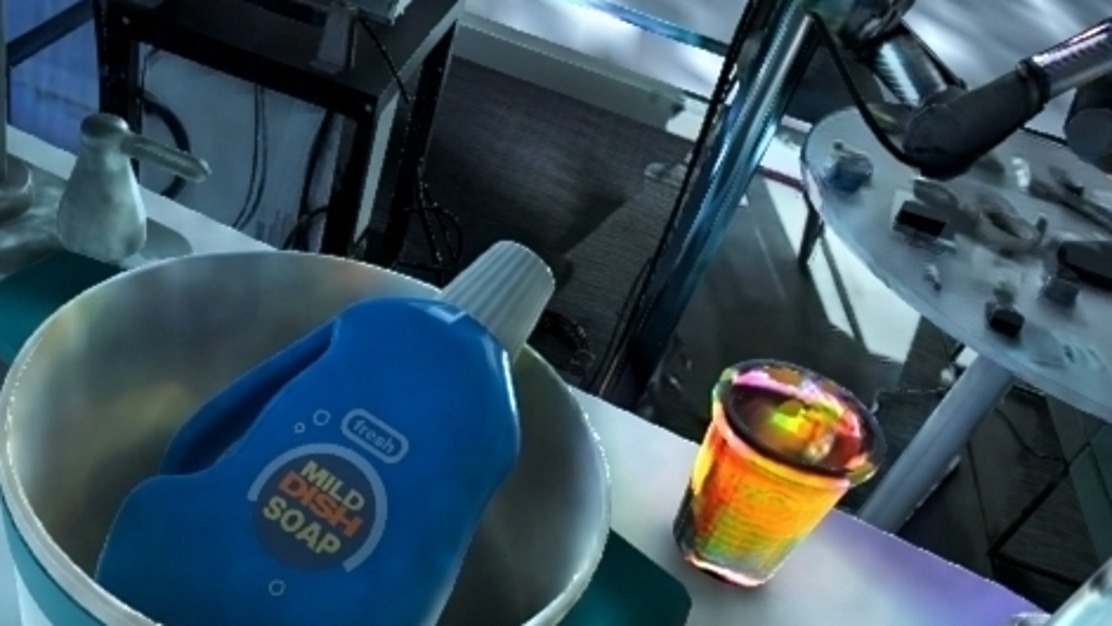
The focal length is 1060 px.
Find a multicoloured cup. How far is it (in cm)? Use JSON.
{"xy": [761, 471], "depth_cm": 30.1}
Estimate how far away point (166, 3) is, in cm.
161.3
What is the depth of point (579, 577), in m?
0.201
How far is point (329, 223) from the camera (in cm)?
170.7
